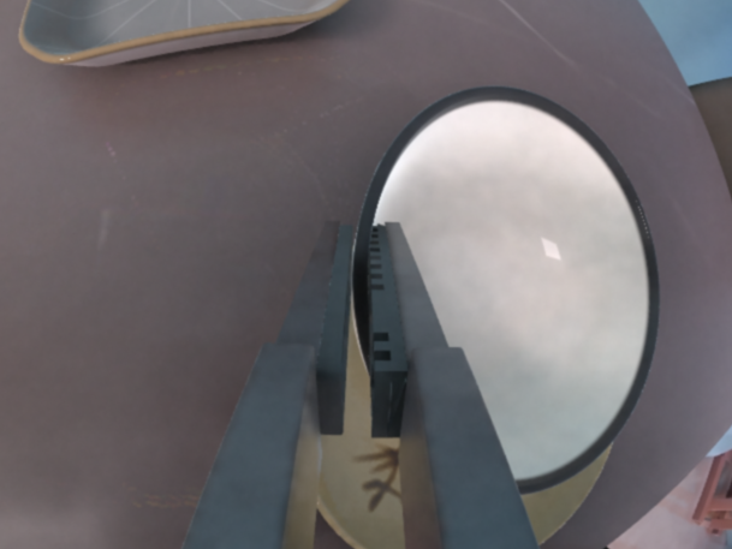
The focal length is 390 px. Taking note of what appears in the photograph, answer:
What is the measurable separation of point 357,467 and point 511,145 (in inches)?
5.92

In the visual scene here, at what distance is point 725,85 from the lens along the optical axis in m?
0.419

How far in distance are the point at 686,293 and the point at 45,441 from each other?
0.486 meters

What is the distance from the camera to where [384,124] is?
21.2cm

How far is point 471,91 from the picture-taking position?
0.299 feet

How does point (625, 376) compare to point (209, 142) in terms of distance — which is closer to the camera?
point (625, 376)

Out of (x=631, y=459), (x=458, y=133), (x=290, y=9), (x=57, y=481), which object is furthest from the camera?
(x=631, y=459)

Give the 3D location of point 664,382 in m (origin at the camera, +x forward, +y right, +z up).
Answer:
(0.248, 0.249, -0.090)

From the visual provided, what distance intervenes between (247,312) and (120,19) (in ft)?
0.663

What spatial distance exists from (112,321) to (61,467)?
0.082m

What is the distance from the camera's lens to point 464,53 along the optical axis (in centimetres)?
24.4

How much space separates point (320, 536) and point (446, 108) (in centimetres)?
19.2

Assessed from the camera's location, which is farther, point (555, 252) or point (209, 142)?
point (209, 142)

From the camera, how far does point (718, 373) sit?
0.281 metres

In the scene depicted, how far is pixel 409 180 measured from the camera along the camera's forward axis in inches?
4.55

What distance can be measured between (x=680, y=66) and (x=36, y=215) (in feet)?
5.468

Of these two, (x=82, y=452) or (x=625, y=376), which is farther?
(x=82, y=452)

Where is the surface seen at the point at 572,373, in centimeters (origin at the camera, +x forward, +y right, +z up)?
(12.8, 7.8, -3.7)

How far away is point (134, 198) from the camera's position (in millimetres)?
167

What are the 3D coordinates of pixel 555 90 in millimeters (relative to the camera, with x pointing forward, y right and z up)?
(266, 155, 150)

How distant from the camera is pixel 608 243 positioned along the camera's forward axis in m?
0.127

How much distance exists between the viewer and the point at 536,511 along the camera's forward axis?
0.181 metres

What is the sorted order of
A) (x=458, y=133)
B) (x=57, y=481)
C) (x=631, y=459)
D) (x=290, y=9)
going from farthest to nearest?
1. (x=631, y=459)
2. (x=290, y=9)
3. (x=57, y=481)
4. (x=458, y=133)
